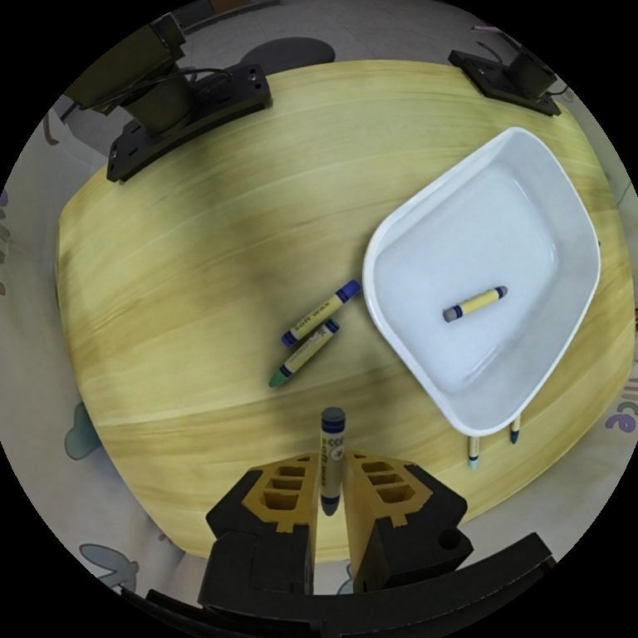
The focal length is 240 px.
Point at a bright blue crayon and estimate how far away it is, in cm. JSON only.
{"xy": [309, 320], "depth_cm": 16.8}
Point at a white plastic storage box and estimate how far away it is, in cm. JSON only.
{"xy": [525, 215], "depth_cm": 15.9}
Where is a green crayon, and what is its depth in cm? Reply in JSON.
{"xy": [331, 322], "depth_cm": 16.7}
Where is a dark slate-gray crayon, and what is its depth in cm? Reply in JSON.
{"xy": [333, 432], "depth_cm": 8.7}
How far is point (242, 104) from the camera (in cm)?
14.4
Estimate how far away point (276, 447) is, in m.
0.187
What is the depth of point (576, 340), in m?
0.168
